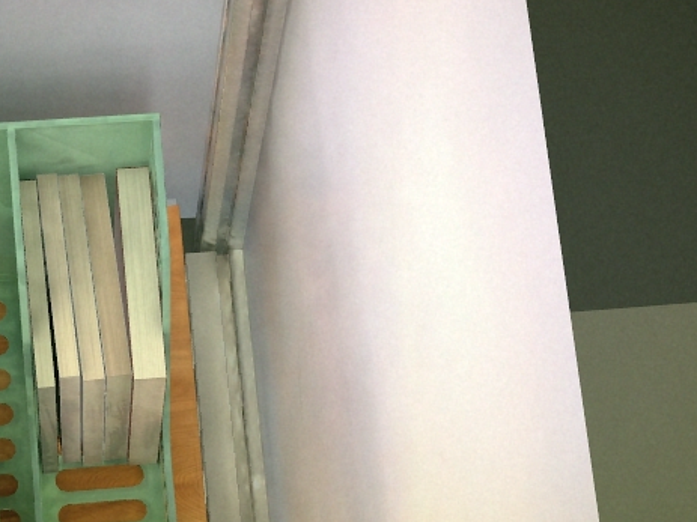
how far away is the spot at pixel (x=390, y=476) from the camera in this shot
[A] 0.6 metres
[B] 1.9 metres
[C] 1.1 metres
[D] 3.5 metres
C
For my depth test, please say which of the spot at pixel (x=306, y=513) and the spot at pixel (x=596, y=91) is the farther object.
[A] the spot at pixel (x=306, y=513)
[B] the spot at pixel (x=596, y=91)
B
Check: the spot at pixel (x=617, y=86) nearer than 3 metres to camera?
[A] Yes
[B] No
A
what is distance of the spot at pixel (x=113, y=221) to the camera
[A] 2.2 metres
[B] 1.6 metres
B
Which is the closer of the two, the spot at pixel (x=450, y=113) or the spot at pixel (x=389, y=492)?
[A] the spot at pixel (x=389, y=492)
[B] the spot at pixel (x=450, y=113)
B
